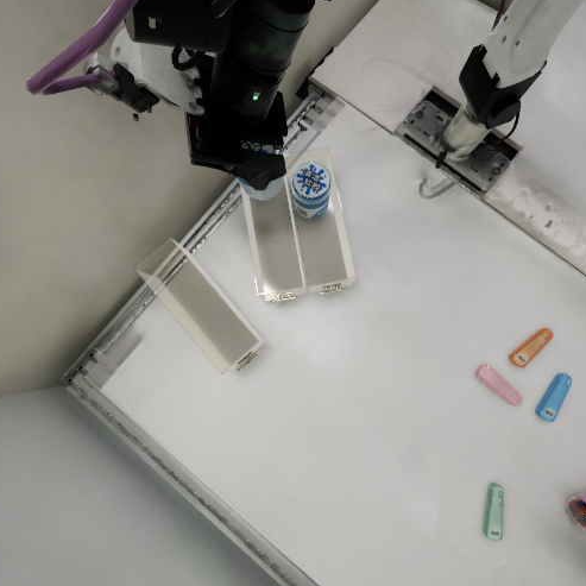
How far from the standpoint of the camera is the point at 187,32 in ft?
0.644

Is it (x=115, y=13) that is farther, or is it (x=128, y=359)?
(x=128, y=359)

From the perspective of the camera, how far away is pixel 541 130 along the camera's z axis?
534mm

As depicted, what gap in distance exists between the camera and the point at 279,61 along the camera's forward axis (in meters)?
0.236

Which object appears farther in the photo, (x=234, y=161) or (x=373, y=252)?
(x=373, y=252)

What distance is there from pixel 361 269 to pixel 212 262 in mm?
277

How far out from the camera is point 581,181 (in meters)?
0.512

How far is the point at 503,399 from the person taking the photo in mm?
460

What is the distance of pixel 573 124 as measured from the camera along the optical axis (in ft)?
1.745

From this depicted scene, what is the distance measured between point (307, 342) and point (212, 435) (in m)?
0.232

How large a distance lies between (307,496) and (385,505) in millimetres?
134

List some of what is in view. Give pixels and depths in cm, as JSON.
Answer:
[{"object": "clear drawer", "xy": [269, 219], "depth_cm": 54.1}, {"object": "translucent pink case", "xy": [484, 371], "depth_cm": 45.9}]

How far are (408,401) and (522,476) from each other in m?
0.226

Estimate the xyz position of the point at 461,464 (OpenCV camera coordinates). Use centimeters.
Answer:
(29.1, 29.7, 44.7)

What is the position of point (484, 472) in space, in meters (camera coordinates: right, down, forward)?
(0.328, 0.310, 0.443)

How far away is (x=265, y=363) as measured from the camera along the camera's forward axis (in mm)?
499

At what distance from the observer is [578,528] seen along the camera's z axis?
1.370 feet
